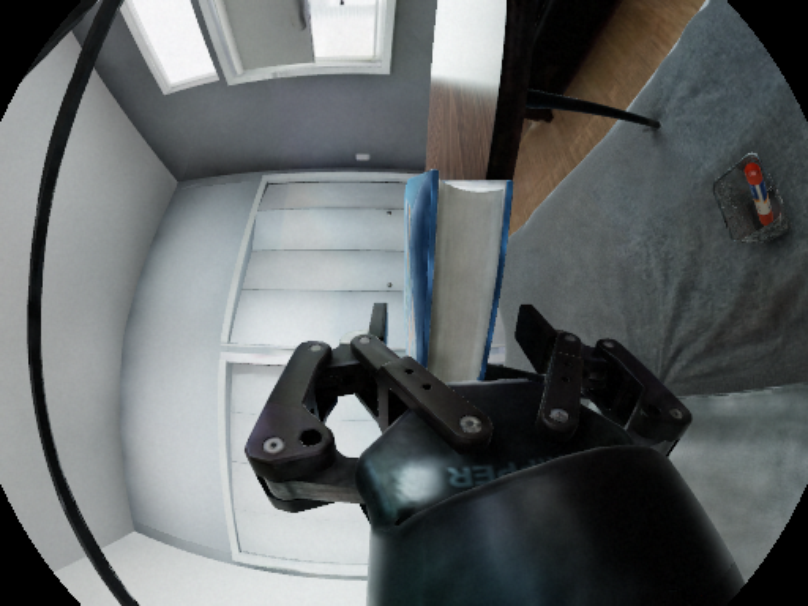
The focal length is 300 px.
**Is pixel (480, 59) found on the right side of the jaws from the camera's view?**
yes

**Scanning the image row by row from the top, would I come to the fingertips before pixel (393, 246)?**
no

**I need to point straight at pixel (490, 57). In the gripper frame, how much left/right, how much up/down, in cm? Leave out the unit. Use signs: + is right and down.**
(1.9, -14.6)

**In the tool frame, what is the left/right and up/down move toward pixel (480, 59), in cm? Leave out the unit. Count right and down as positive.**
(1.9, -15.3)

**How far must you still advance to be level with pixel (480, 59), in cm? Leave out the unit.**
2.9

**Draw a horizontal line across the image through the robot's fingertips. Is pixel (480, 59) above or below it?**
above

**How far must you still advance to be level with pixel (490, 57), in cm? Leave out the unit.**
0.8

